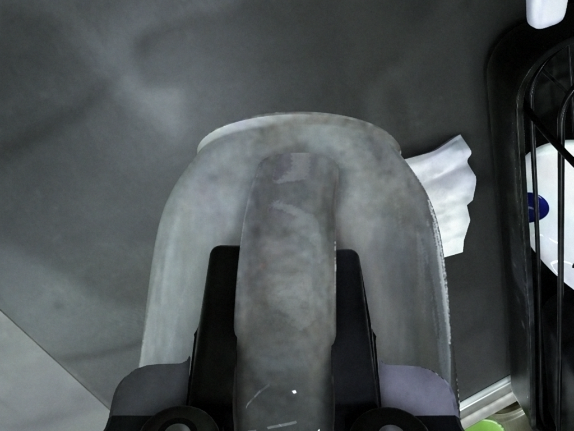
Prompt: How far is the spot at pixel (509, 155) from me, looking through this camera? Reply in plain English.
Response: Roughly 40.7 cm.

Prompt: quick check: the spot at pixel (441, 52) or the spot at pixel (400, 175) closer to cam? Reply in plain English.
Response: That would be the spot at pixel (400, 175).

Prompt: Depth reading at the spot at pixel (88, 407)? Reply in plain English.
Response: Roughly 169.1 cm.

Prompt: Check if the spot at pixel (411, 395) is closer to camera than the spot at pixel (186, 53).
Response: yes

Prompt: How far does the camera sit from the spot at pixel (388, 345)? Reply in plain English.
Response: The depth is 14.7 cm.

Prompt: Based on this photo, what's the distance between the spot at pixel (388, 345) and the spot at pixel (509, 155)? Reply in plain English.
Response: Roughly 29.0 cm.

